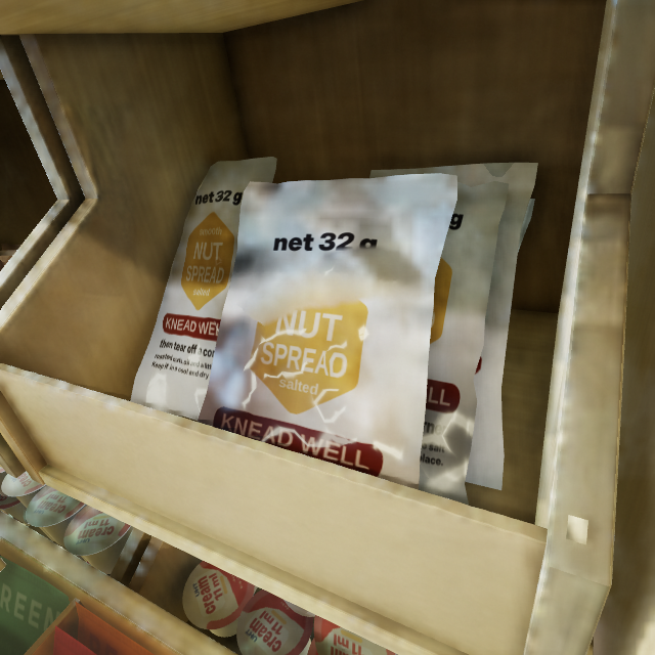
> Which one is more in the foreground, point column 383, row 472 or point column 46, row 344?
point column 383, row 472
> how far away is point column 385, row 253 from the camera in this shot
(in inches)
~5 inches
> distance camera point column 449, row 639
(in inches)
~3 inches
